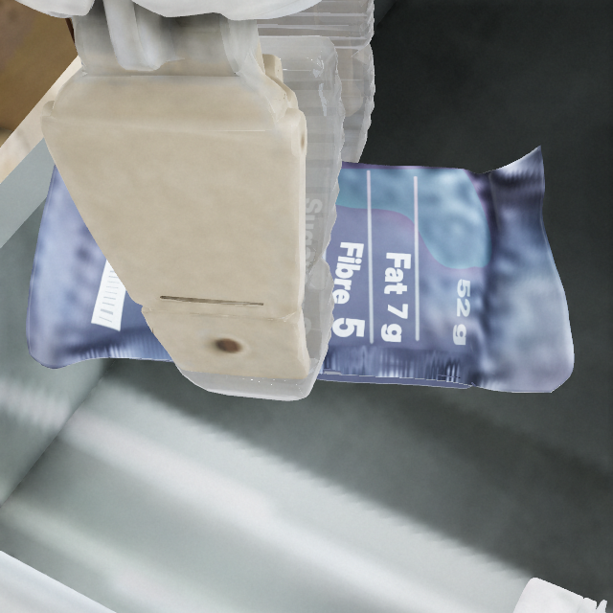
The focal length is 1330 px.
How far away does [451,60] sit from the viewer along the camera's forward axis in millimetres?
575

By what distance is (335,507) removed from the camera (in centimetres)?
44.2

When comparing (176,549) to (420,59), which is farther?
(420,59)

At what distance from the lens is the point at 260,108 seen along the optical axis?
0.708ft

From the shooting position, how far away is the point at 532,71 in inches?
22.40

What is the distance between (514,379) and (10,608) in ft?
0.405

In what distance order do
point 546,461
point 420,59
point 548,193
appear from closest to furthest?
point 546,461, point 548,193, point 420,59

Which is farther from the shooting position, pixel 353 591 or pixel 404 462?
pixel 404 462

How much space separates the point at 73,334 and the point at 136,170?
0.281ft

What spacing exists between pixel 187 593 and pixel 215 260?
208 millimetres

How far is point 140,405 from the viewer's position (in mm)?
469

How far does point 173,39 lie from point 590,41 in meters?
0.403

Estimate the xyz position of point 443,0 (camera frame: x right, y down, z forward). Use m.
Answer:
(0.062, -0.138, 0.599)

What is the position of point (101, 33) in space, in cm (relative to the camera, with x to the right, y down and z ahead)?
(-3.3, -4.4, 21.3)

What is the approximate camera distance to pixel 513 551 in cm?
43.0

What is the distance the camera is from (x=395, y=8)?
59.7 centimetres

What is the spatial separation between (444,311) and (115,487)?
192 millimetres

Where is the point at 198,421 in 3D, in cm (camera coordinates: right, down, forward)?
(-3.8, 4.0, 46.4)

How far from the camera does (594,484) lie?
1.458 ft

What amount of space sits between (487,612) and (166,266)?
0.707 feet

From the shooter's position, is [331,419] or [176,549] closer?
[176,549]

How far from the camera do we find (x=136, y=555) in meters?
0.433

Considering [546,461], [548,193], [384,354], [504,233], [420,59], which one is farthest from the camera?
[420,59]
